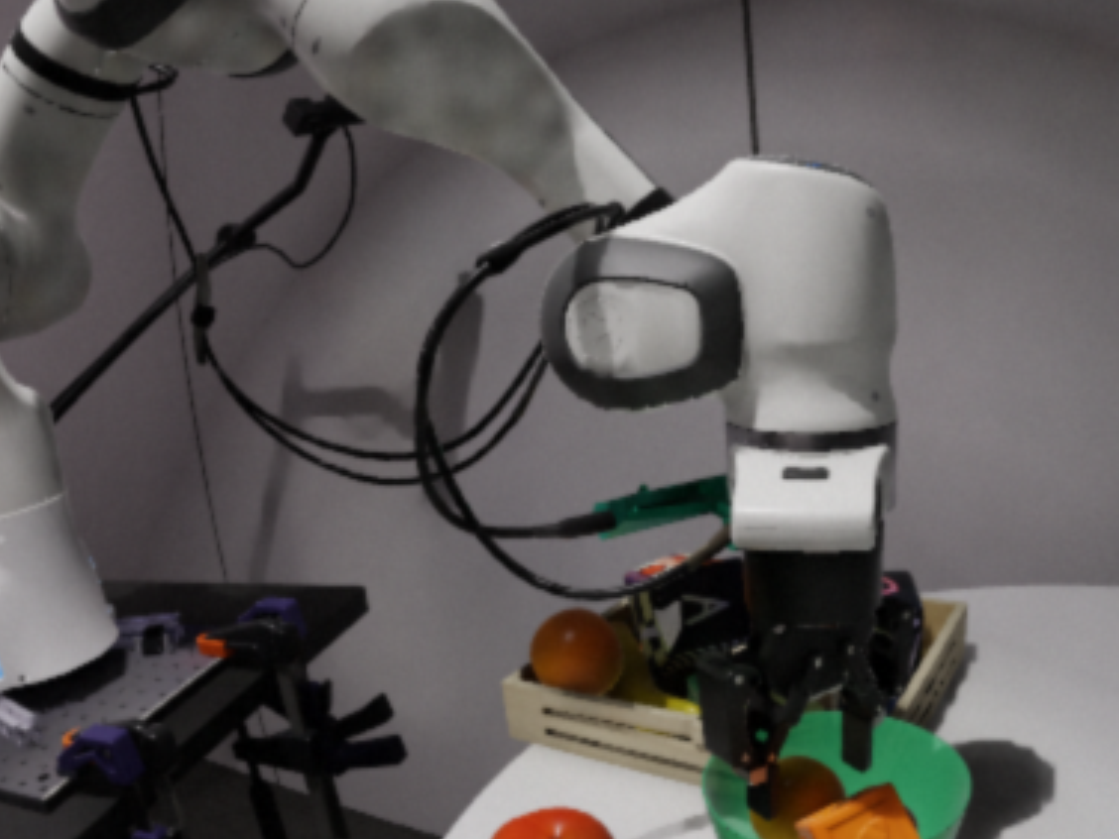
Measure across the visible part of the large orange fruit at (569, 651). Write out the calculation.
Physical size: about 7.1 cm
Edges: (529, 651), (621, 651)
Size in the image = 621 - 529 = 92 px
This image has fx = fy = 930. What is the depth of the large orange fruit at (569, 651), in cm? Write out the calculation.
Depth = focal length * physical size / size in the image = 930 * 7.1 / 92 = 71.8 cm
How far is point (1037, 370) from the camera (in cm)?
106.1
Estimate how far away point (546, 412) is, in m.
1.357
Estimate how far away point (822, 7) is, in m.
1.005
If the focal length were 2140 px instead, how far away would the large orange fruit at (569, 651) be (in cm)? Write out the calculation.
Depth = focal length * physical size / size in the image = 2140 * 7.1 / 92 = 165.2 cm
